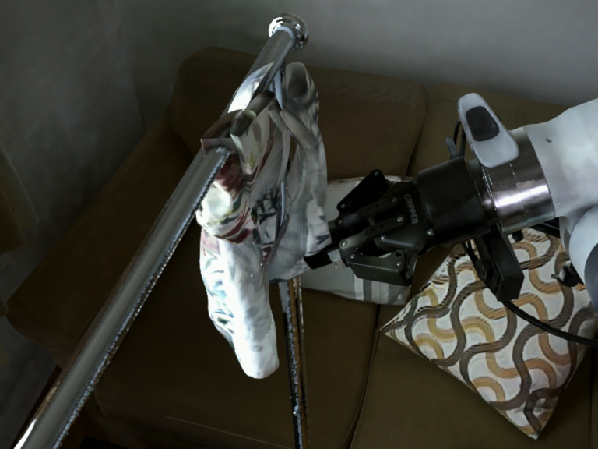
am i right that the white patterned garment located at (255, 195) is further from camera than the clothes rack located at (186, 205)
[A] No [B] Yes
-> [B] Yes
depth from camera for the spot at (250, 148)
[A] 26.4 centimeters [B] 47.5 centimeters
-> [B] 47.5 centimeters
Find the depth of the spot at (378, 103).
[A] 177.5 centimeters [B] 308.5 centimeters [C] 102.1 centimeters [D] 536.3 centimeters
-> [A] 177.5 centimeters
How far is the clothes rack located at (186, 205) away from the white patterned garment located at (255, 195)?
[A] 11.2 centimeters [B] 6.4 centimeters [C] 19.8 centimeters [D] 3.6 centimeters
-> [A] 11.2 centimeters
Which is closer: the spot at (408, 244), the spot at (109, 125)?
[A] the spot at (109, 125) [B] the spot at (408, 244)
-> [B] the spot at (408, 244)
